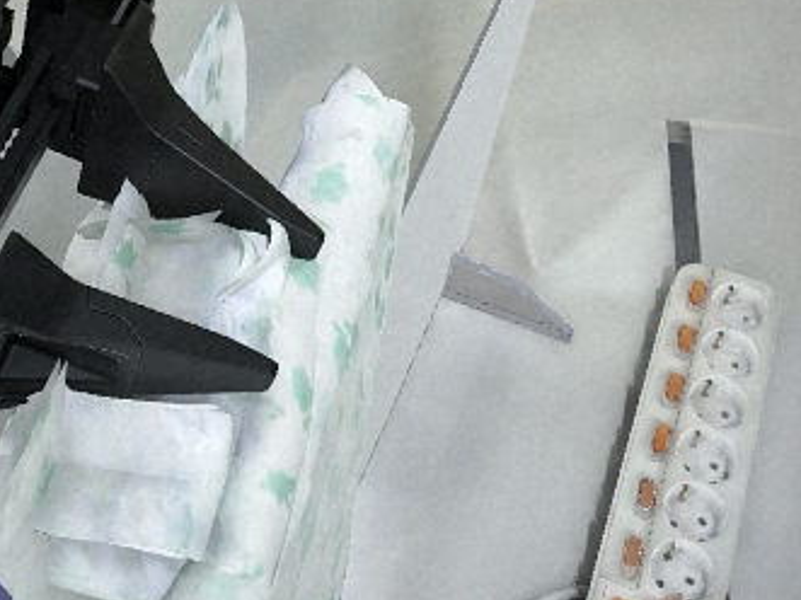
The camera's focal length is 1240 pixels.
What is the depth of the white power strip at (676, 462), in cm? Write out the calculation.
Actual size ≈ 7.7 cm
Edges: (627, 450), (747, 480)
Size in pixels = √((747 − 627)² + (480 − 450)²) = 124 px
Depth = focal length × actual size ÷ size in pixels = 1240 × 7.7 ÷ 124 = 77.0 cm
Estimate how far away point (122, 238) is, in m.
0.332
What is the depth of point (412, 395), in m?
0.874
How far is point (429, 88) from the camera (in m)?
1.062
